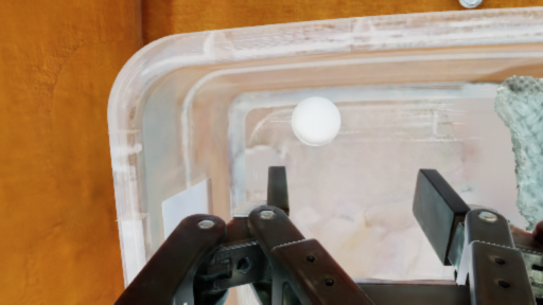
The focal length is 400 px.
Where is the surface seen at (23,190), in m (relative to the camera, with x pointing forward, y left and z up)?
(0.238, 0.147, -0.022)

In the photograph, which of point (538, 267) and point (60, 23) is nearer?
point (538, 267)

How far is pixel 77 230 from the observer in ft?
0.918

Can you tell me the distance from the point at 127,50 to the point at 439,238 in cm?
26.9

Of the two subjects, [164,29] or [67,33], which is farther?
[164,29]

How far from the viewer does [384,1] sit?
294mm

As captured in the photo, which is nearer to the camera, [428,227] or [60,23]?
[428,227]

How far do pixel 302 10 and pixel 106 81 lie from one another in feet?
0.511

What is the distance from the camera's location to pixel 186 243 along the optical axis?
108 millimetres

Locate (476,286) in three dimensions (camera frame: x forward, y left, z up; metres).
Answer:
(0.088, -0.045, -0.030)

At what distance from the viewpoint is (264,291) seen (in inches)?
4.86

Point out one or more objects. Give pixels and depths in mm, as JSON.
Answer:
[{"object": "white ball", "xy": [310, 115], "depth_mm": 276}]

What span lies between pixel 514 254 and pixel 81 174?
263 mm

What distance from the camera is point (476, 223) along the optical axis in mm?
119

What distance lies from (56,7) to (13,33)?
0.035 m

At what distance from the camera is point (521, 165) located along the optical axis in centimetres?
24.4

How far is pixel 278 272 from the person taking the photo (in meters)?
0.101

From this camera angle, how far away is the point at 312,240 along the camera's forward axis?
103mm
